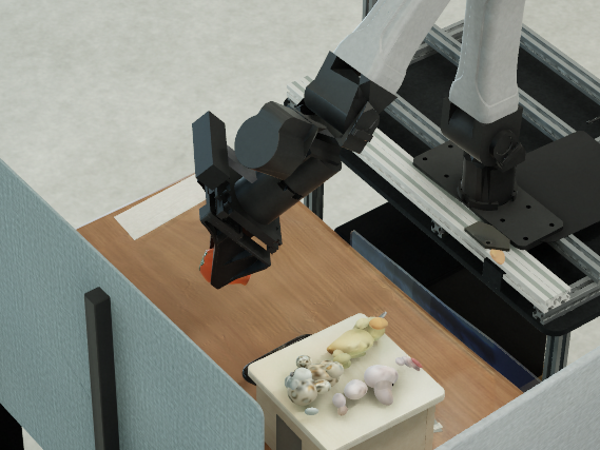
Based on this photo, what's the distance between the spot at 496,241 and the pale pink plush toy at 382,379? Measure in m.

0.36

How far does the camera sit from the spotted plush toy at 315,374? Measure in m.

2.22

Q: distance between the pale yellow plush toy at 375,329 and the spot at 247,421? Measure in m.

0.31

